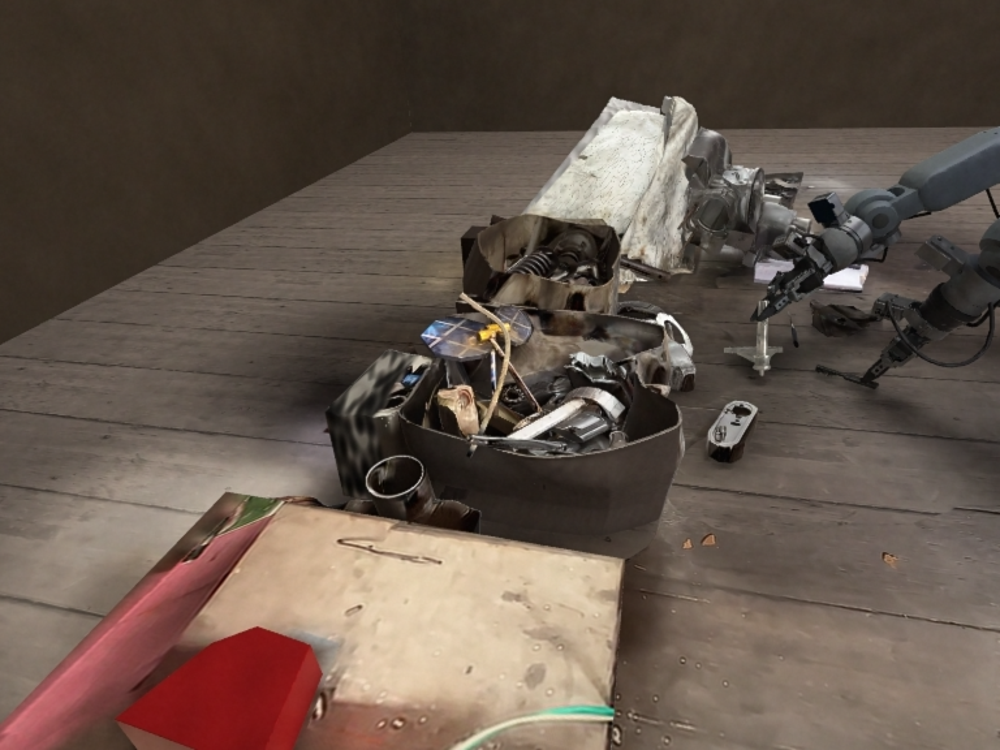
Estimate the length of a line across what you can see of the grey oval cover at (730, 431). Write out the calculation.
Actual size ≈ 5.5 cm
Edges: (714, 423), (749, 440)
Size in pixels = √((749 - 714)² + (440 - 423)²) = 39 px
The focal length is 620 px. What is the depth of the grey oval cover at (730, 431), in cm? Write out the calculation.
Distance = focal length × actual size / size in pixels = 620 × 5.5 / 39 = 87.4 cm
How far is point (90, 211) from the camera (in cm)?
156.5
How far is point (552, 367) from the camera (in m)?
1.062
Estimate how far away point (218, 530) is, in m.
0.656
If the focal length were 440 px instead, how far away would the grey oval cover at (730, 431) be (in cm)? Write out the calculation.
Distance = focal length × actual size / size in pixels = 440 × 5.5 / 39 = 62.1 cm
